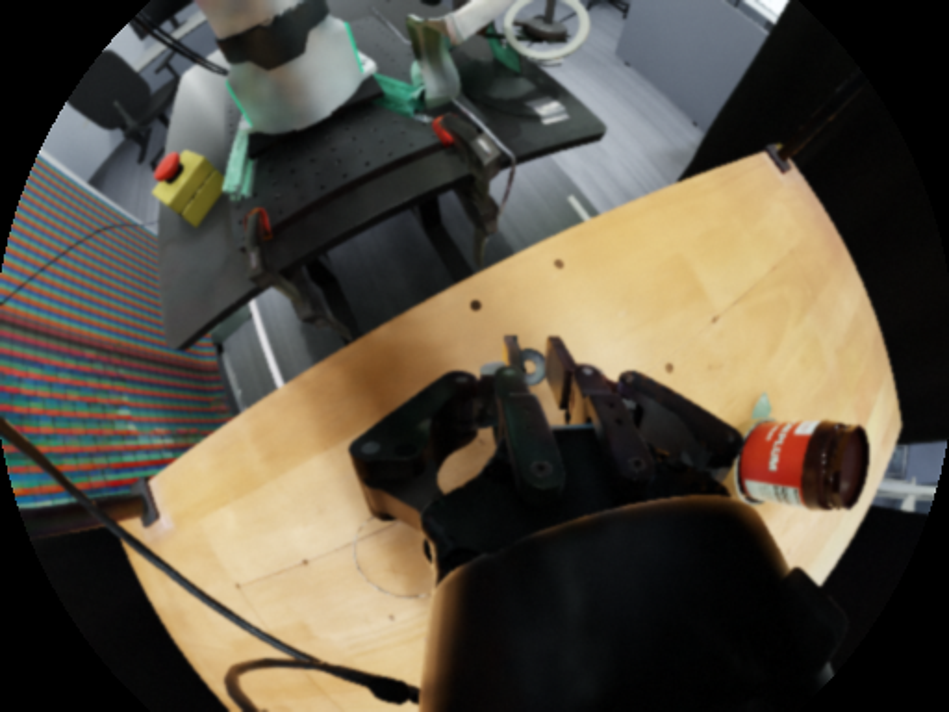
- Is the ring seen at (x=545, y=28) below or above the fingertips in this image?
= above
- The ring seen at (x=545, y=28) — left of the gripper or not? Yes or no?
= no
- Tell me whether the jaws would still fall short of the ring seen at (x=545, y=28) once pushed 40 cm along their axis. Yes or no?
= no
